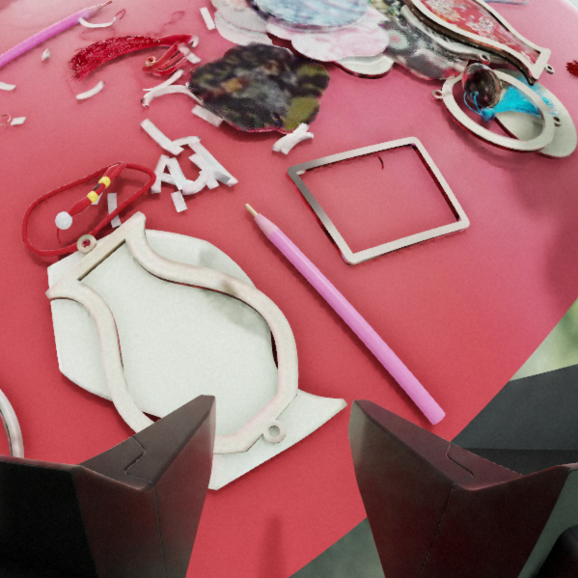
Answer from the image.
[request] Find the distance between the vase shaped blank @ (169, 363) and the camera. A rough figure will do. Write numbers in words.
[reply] seven inches
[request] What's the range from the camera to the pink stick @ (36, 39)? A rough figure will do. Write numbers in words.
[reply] nine inches
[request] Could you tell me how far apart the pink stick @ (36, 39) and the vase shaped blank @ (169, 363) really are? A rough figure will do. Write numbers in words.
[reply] ten inches
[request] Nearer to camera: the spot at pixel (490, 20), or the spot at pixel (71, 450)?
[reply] the spot at pixel (71, 450)
